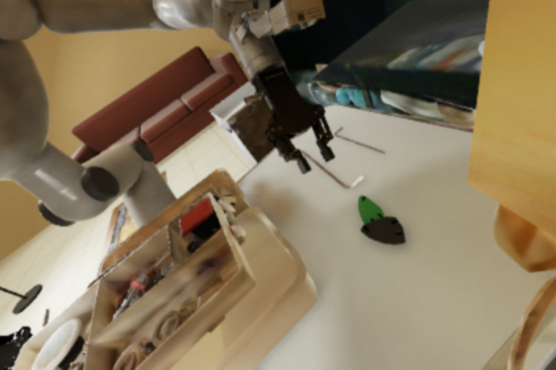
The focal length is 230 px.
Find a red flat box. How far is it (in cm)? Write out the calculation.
Position in the image: (187, 220)
Edges: (180, 228), (210, 204)
Size in the image = √((210 - 180)² + (228 - 204)²) = 38 px
Real size ≈ 4.7 cm
Distance = focal length · real size / size in the image = 230 · 4.7 / 38 = 28.4 cm
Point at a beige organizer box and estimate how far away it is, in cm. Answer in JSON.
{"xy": [250, 312], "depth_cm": 38.0}
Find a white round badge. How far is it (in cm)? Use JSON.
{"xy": [62, 344], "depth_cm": 26.9}
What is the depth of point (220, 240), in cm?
27.2
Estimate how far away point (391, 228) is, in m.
0.349
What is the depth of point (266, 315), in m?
0.280
